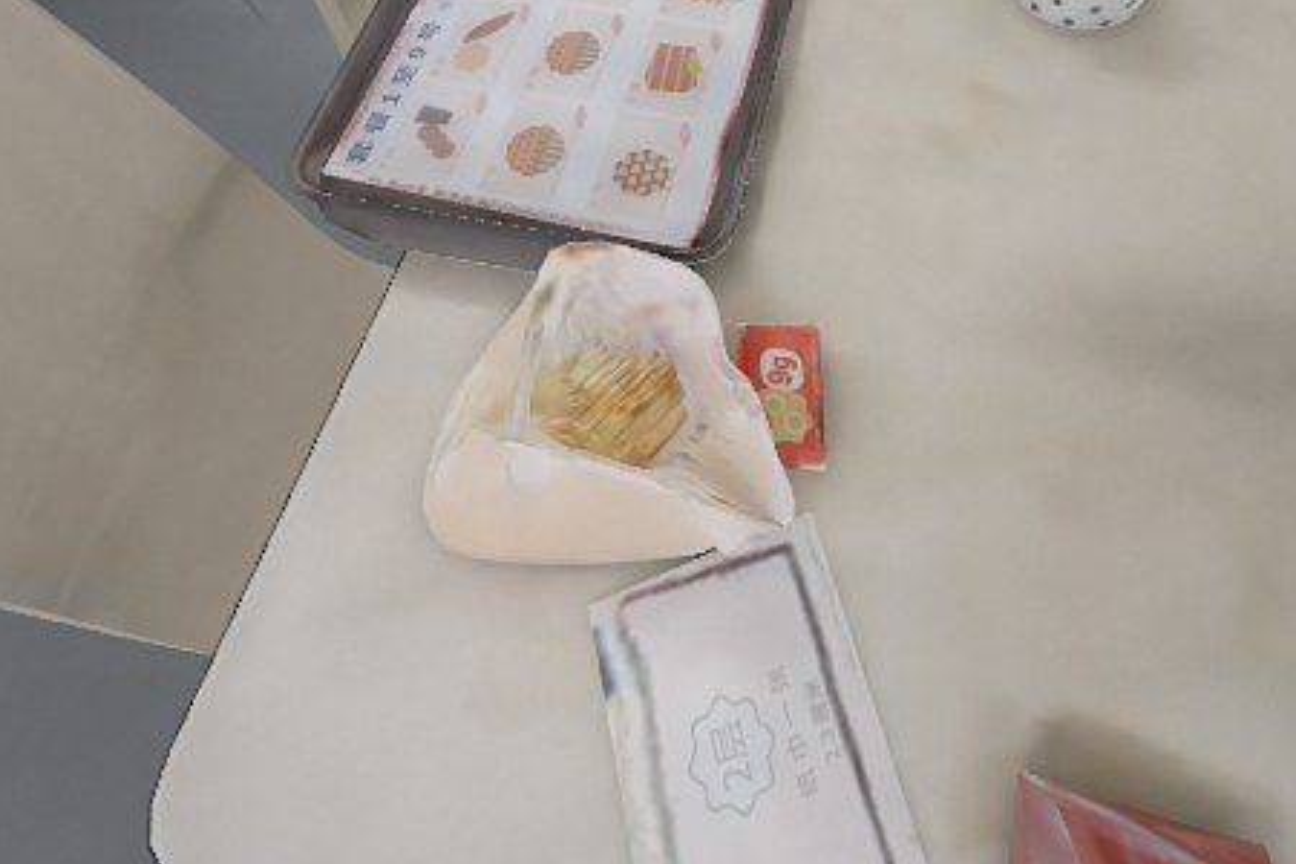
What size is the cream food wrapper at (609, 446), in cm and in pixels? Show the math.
True size ≈ 16.1 cm
Edge pixels: (609, 241), (609, 561)
Size in pixels = 561 − 241 = 320 px
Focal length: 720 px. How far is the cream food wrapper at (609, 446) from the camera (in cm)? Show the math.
Depth = focal length × true size ÷ size in pixels = 720 × 16.1 ÷ 320 = 36.2 cm
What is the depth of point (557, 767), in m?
0.33
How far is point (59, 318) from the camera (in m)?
0.51
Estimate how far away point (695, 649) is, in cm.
34.7
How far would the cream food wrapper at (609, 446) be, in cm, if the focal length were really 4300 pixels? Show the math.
Depth = focal length × true size ÷ size in pixels = 4300 × 16.1 ÷ 320 = 216.3 cm
